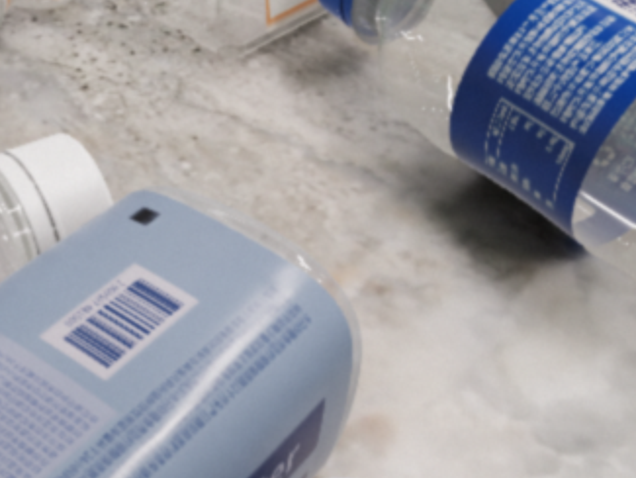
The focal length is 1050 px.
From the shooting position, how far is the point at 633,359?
0.833 ft

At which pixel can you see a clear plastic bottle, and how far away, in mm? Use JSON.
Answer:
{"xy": [200, 335], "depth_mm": 165}

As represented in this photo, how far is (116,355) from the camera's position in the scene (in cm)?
15.9

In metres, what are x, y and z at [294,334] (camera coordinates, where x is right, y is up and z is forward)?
(-0.004, -0.016, 0.172)

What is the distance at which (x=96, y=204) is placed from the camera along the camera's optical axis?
0.690ft

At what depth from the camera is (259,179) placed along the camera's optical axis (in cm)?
29.1

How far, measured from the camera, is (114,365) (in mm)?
158

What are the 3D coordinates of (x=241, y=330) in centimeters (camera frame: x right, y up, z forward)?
(-1.2, -1.5, 16.8)

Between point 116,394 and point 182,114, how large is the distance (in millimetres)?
169

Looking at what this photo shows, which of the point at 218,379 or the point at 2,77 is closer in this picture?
the point at 218,379

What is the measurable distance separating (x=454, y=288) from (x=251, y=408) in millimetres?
114

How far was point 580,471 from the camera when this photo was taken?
226 millimetres

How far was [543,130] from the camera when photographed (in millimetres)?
258

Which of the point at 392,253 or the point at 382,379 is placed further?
the point at 392,253

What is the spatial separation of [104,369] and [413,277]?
0.125 metres

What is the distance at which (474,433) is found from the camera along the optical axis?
9.08 inches

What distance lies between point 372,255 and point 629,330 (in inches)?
2.52

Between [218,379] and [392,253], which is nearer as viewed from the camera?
[218,379]
